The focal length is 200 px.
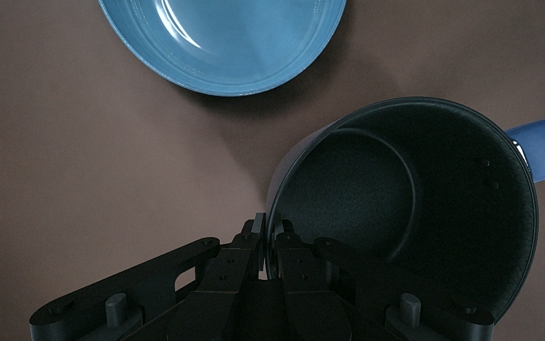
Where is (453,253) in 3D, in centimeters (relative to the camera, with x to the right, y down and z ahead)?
(15.1, 6.9, 16.8)

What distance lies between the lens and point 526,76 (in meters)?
0.213

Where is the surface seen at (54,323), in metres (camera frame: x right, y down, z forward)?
(-0.056, 0.039, 0.051)

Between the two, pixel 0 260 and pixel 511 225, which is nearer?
pixel 511 225

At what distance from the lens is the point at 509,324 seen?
25.1cm

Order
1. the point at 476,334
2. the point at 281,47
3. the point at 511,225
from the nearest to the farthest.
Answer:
1. the point at 476,334
2. the point at 511,225
3. the point at 281,47

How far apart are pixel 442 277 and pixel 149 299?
21.2cm

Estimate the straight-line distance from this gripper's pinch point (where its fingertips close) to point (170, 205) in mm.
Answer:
118

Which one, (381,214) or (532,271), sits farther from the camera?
(532,271)

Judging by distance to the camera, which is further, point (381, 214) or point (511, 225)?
point (381, 214)

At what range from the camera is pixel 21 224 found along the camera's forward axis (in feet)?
0.629

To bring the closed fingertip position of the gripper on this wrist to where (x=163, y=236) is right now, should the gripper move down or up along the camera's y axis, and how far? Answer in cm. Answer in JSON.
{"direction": "down", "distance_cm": 2.6}

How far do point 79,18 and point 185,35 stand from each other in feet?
0.303

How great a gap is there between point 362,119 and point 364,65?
0.082 m

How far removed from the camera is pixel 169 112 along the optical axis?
0.190 metres

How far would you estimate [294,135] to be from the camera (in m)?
0.202

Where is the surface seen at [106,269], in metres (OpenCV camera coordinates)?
(-0.168, 0.100, 0.203)

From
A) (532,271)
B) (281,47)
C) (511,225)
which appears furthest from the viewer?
(532,271)

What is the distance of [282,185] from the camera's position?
10.8 cm

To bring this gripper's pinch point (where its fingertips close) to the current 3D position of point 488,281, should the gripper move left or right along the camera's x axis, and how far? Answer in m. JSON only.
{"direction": "right", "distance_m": 0.155}

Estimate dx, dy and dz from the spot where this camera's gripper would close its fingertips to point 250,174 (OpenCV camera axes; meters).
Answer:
(-0.019, -0.037, 0.064)

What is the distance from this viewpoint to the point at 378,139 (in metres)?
0.197

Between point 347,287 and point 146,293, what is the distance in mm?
82

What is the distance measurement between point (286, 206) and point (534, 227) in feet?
0.542

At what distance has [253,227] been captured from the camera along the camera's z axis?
0.115 metres

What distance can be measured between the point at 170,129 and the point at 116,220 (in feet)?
0.345

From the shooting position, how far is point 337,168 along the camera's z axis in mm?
197
